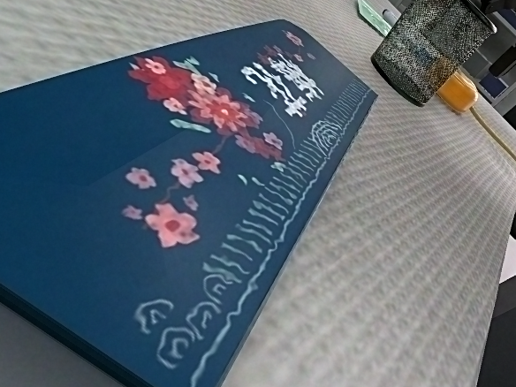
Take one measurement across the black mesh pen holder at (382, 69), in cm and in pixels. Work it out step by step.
Actual size ≈ 8.1 cm
Edge pixels: (401, 14), (457, 69)
Apparent size = √((457 - 401)² + (69 - 14)²) = 78 px
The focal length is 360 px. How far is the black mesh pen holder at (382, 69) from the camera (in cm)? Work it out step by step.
Distance = focal length × actual size / apparent size = 360 × 8.1 / 78 = 37.4 cm
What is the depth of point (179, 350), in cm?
4.9
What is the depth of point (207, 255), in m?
0.061
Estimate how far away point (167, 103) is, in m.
0.079
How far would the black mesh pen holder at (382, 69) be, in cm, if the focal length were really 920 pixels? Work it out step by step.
Distance = focal length × actual size / apparent size = 920 × 8.1 / 78 = 95.5 cm
